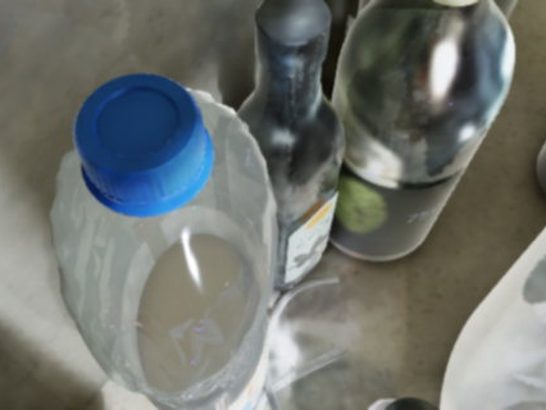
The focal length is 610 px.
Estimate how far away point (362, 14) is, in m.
0.314
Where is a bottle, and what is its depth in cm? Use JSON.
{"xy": [151, 237], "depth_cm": 19.9}
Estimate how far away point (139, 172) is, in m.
0.172
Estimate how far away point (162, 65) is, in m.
0.266
